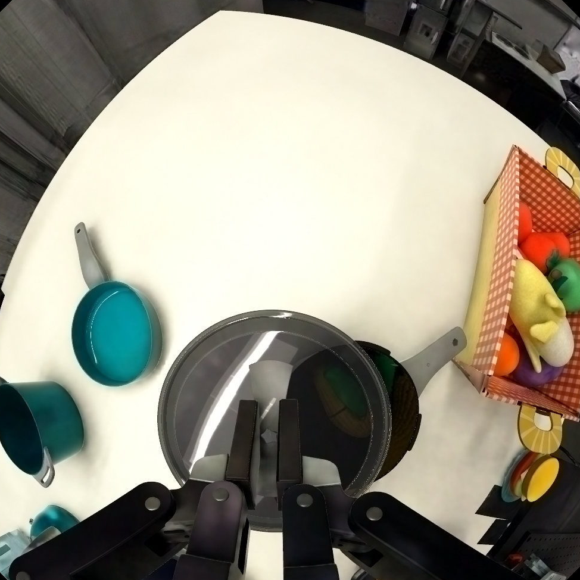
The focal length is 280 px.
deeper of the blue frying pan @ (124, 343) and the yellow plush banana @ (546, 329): the blue frying pan
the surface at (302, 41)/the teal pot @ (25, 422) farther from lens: the surface at (302, 41)
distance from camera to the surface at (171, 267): 28.5 cm
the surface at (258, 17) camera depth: 37.2 cm
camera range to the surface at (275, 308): 27.7 cm
